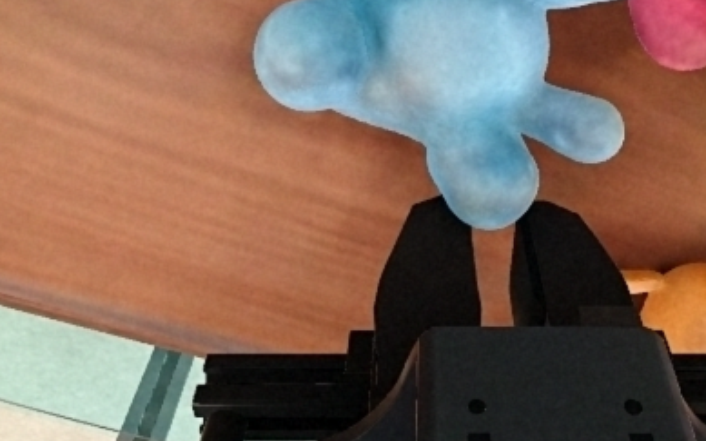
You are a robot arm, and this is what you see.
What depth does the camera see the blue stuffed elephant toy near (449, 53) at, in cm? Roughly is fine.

12 centimetres

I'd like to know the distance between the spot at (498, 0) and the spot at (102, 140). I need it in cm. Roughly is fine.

10 centimetres

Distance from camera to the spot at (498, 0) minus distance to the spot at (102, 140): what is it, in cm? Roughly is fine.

-5 centimetres

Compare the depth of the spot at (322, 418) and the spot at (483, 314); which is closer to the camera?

the spot at (322, 418)

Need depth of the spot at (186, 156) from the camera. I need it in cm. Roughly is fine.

18 centimetres

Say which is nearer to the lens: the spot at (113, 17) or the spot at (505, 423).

the spot at (505, 423)

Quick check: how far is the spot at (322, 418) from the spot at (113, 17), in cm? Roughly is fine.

9 centimetres

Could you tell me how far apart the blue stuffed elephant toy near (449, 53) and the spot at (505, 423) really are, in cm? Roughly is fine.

7 centimetres

